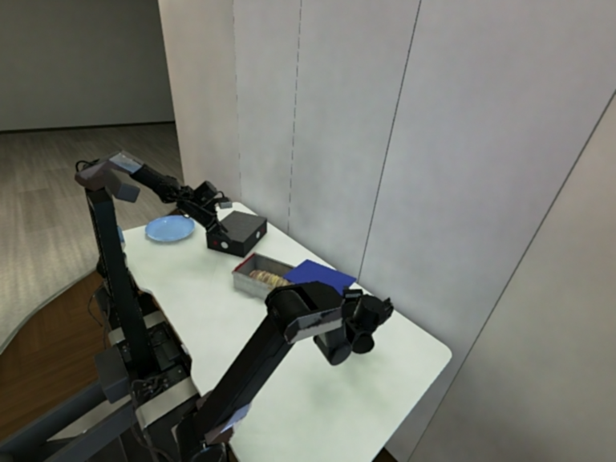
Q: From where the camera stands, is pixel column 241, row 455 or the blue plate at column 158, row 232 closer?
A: pixel column 241, row 455
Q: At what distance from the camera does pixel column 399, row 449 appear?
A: about 116.9 cm
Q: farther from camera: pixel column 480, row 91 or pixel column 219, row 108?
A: pixel column 219, row 108
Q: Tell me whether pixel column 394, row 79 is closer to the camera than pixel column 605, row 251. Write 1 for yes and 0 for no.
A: 0
